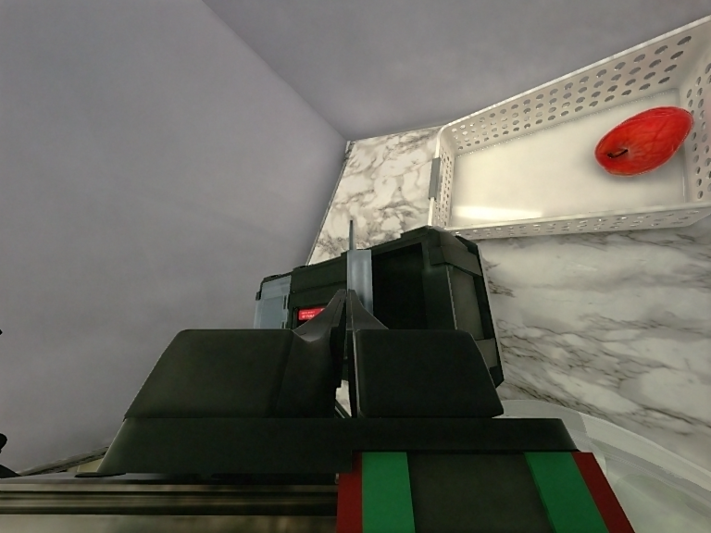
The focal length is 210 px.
Say the depth of the white plastic basket seen at (x=561, y=164).

About 32.4 centimeters

Say the depth of the red fake fruit seen at (x=658, y=133).

About 22.3 centimeters

Say the depth of the surface at (x=650, y=417).

About 22.9 centimeters

Say the depth of the surface at (x=20, y=357).

About 39.7 centimeters

Say the depth of the surface at (x=414, y=263).

About 25.7 centimeters

Say the depth of the surface at (x=448, y=321).

About 19.4 centimeters

I need to know which of the surface at (x=391, y=248) and the surface at (x=312, y=30) is farther from the camera.

The surface at (x=312, y=30)

